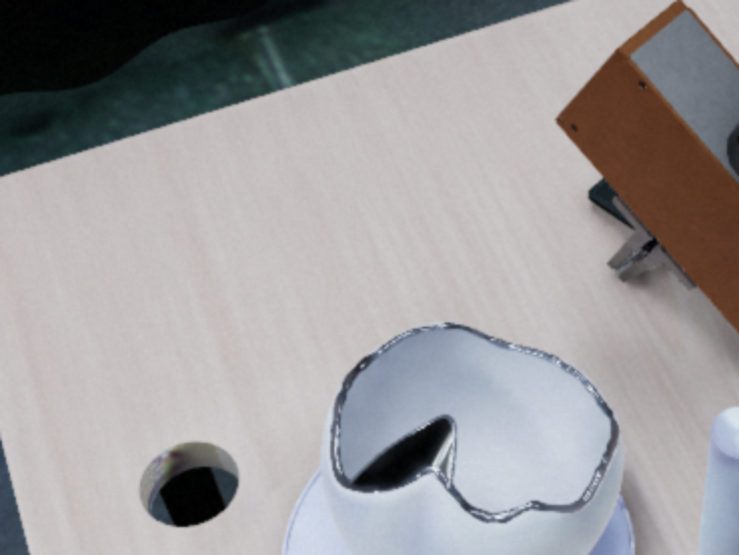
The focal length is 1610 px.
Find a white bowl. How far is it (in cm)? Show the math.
Location: (431, 491)
Edges: (324, 426), (608, 521)
Size in the image = √((608 - 324)² + (521 - 426)²) = 299 px
True size ≈ 13.0 cm
Distance = focal length × true size / size in the image = 1610 × 13.0 / 299 = 70.0 cm
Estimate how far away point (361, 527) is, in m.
0.683
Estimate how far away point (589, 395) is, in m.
0.745
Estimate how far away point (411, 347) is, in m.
0.752
